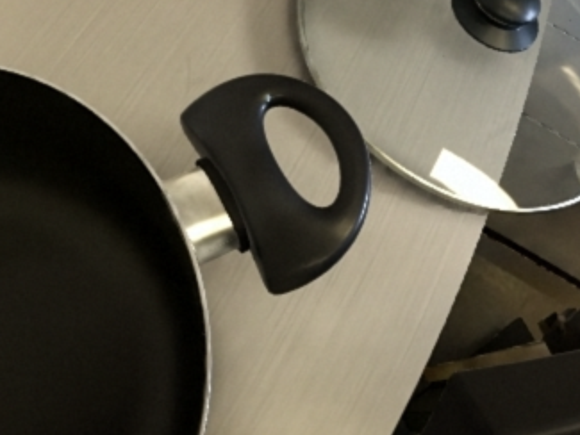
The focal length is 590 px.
**Question:** Give the depth of the surface at <247, 102> relative to the camera. In centimetres, please. Just the number.
**Answer:** 21.2

**Question:** Is the glass lid @ <522, 68> more distant from the camera than 50 cm?
**Answer:** No

**Question:** closest to cam between the surface at <154, 280> and the surface at <290, 138>?
**Answer:** surface at <154, 280>

**Question:** Say the depth of the surface at <389, 421>. In centimetres, please. Just the number.
**Answer:** 28.6

**Question:** Camera distance of the surface at <38, 334>? In centimetres, please. Just the number.
**Answer:** 27.6

**Question:** How far away does the surface at <27, 191> sit from the point where this was shot? In centimetres, please. Just the number.
**Answer:** 29.5

**Question:** What's the depth to the surface at <109, 127>? In centimetres, please. Just the number.
**Answer:** 20.7

**Question:** Not the pixel distance, the real one: how far is the glass lid @ <522, 68> from the surface at <38, 334>? In centimetres, please. Just the number.
**Answer:** 31.2

